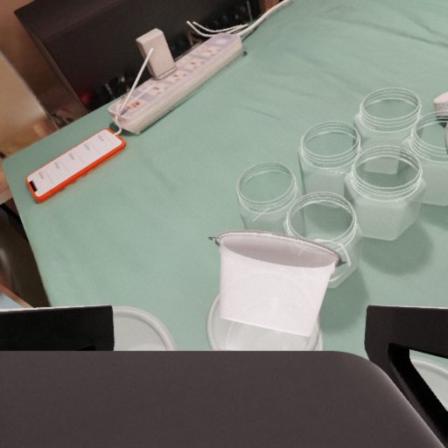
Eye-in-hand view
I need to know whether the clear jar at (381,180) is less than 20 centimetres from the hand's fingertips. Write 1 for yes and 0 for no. 0
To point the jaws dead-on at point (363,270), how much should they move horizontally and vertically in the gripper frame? 12.0 centimetres right, 4.2 centimetres down
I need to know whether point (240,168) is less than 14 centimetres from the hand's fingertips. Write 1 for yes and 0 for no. 0
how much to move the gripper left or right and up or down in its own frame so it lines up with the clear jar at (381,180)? 14.9 centimetres right, 3.7 centimetres up
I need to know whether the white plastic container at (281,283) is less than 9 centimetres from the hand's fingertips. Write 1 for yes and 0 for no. 1
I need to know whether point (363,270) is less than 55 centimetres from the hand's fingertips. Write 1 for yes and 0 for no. 1
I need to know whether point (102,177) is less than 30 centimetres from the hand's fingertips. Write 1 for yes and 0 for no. 0
